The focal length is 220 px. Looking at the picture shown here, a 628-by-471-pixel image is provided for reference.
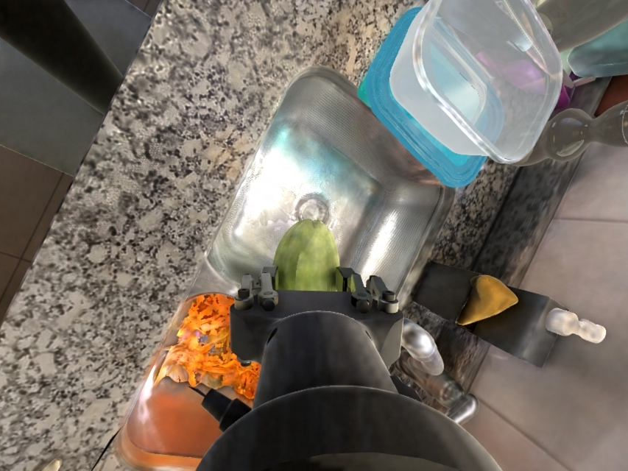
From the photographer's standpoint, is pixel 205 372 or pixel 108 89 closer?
pixel 205 372

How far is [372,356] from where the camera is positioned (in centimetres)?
7.4

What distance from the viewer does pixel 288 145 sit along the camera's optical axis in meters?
0.452

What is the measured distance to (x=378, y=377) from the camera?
64 mm

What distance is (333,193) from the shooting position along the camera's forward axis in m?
0.511

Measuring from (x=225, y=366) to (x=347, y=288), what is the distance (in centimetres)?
41.5

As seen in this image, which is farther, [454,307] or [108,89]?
[108,89]

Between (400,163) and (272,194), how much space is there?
0.853 feet

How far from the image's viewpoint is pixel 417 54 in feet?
0.822

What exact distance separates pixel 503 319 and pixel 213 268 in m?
0.408

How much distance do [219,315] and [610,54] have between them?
0.760m

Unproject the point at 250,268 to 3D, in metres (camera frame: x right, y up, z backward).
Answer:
(-0.123, -0.061, -0.403)

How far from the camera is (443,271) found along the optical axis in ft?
1.284

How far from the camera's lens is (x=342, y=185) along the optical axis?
0.515 meters

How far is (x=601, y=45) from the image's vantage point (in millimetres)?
381

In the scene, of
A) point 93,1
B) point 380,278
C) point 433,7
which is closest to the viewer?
point 380,278

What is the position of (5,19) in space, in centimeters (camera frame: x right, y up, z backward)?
(-46.7, 32.9, -27.9)

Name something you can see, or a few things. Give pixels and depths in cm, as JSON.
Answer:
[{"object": "clear glass container", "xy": [618, 126], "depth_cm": 33.1}, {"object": "dark sponge holder", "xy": [526, 344], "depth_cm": 31.1}, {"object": "clear plastic container", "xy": [422, 67], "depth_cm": 25.5}]
